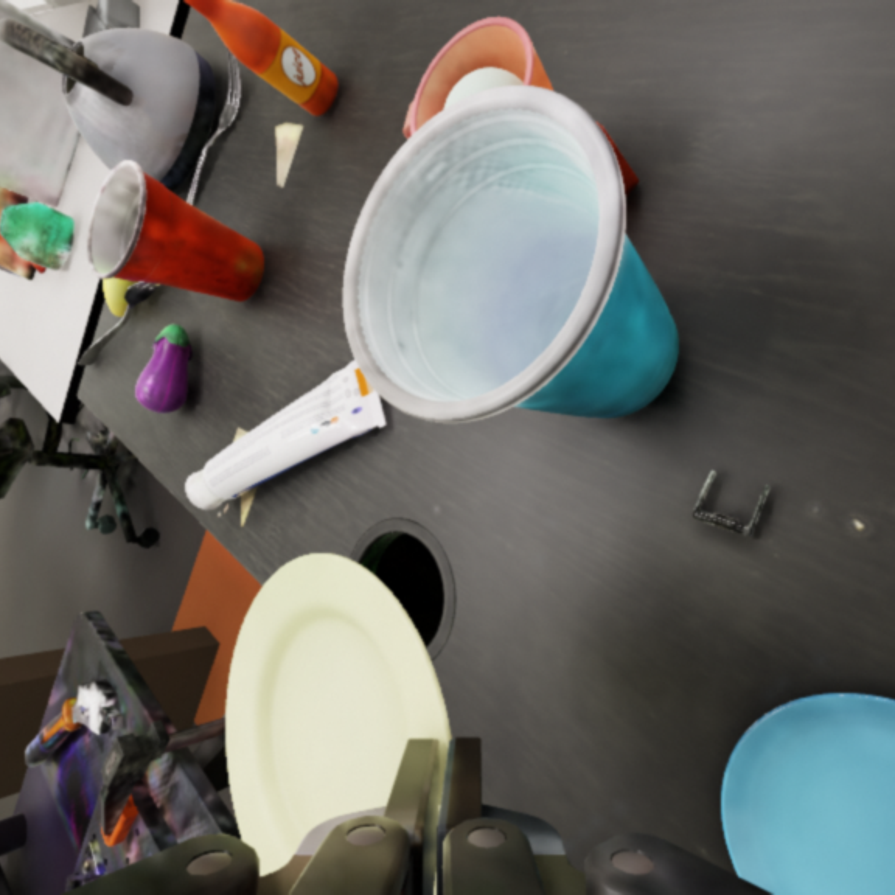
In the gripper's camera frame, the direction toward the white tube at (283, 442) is up.
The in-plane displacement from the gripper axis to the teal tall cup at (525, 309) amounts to 3.0 centimetres right and 15.4 centimetres up.
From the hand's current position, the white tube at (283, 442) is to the left.
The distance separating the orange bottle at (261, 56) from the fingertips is 43.4 centimetres.
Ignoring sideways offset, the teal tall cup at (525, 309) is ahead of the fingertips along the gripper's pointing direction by 12.0 centimetres.
